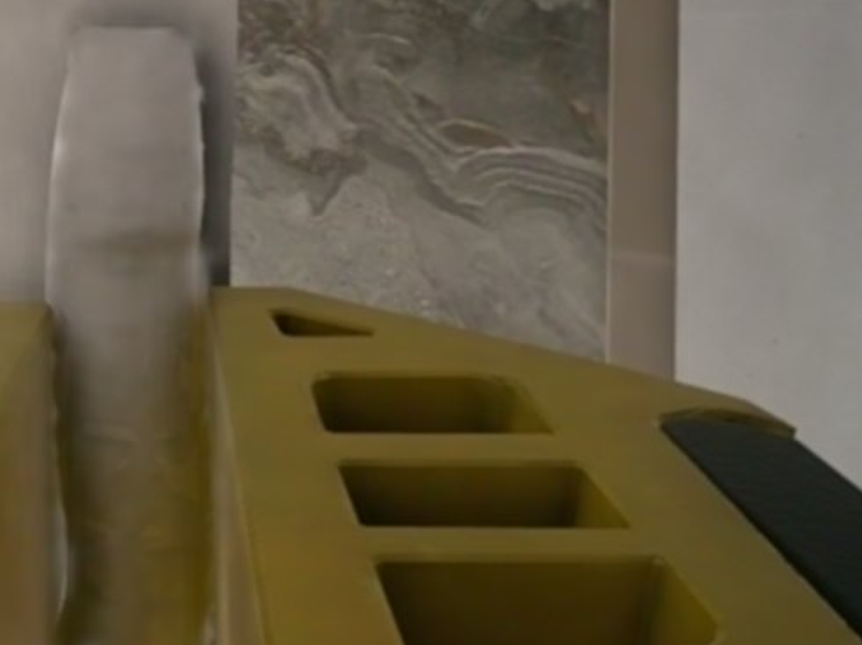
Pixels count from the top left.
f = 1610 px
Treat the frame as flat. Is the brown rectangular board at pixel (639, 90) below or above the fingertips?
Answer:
Above
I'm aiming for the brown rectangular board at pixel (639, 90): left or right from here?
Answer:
Right
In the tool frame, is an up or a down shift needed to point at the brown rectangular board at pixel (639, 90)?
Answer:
Down
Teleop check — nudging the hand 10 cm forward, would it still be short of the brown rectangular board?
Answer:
Yes
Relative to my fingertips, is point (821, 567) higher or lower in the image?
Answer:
Lower
